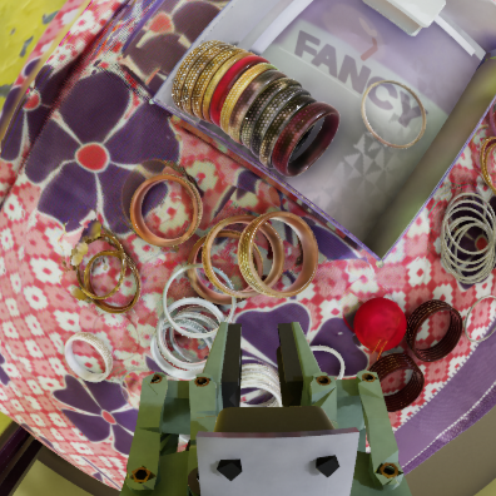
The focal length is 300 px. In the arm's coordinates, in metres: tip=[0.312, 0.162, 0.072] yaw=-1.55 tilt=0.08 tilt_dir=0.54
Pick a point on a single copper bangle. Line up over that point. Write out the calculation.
Single copper bangle: pixel (137, 209)
Going straight down, the gripper lands at: (261, 293)
Gap right in the image ≈ -0.113 m
Gap up in the image ≈ 0.068 m
Image right, in the arm's axes = (cos(yaw), sin(yaw)) = (cos(-1.55), sin(-1.55)) = (0.021, -1.000)
Image up, in the arm's axes = (-sin(yaw), cos(yaw)) = (1.000, 0.021)
Move = gap right × image right + gap up × image up = -0.113 × (0.021, -1.000) + 0.068 × (1.000, 0.021) = (0.066, 0.114) m
Target = tip + move = (0.312, 0.162) + (0.066, 0.114) = (0.378, 0.276) m
Distance to move = √(0.066² + 0.114²) = 0.132 m
Lined up before moving (within 0.02 m)? 0.132 ≥ 0.02, so no
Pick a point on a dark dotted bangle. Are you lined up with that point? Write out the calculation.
Dark dotted bangle: pixel (257, 104)
Going straight down, the gripper lands at: (261, 293)
Gap right in the image ≈ -0.002 m
Gap up in the image ≈ 0.141 m
Image right, in the arm's axes = (cos(yaw), sin(yaw)) = (cos(-1.55), sin(-1.55)) = (0.021, -1.000)
Image up, in the arm's axes = (-sin(yaw), cos(yaw)) = (1.000, 0.021)
Move = gap right × image right + gap up × image up = -0.002 × (0.021, -1.000) + 0.141 × (1.000, 0.021) = (0.141, 0.005) m
Target = tip + move = (0.312, 0.162) + (0.141, 0.005) = (0.453, 0.167) m
Distance to move = √(0.141² + 0.005²) = 0.141 m
Lined up (within 0.02 m)? 0.141 ≥ 0.02, so no
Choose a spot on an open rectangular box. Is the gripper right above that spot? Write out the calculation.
Open rectangular box: pixel (380, 198)
Going straight down, the gripper lands at: (261, 293)
Gap right in the image ≈ 0.108 m
Gap up in the image ≈ 0.080 m
Image right, in the arm's axes = (cos(yaw), sin(yaw)) = (cos(-1.55), sin(-1.55)) = (0.021, -1.000)
Image up, in the arm's axes = (-sin(yaw), cos(yaw)) = (1.000, 0.021)
Move = gap right × image right + gap up × image up = 0.108 × (0.021, -1.000) + 0.080 × (1.000, 0.021) = (0.082, -0.106) m
Target = tip + move = (0.312, 0.162) + (0.082, -0.106) = (0.394, 0.056) m
Distance to move = √(0.082² + (-0.106)²) = 0.134 m
Lined up (within 0.02 m)? 0.134 ≥ 0.02, so no
